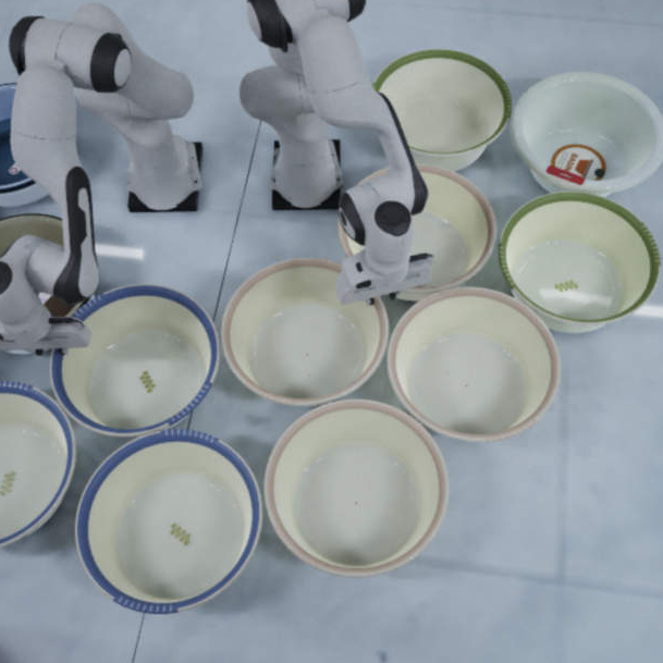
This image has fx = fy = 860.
So how far away from us is the pink rimmed cream basin at column 269, row 336 in this picture? [m]
1.99
ok so pixel column 83, row 467 and the white basin at column 551, row 119, which one is further away from the camera in this shot
white basin at column 551, row 119
How far back from the lens is the green rimmed cream basin at column 572, row 262? [m]
2.06
Could you check if the blue rimmed cream basin at column 122, row 385 is closer to the camera than 1 m? (Y/N)
N
Let me check the distance from the pink rimmed cream basin at column 269, row 336 to the green rimmed cream basin at column 572, row 262. [m]
0.74
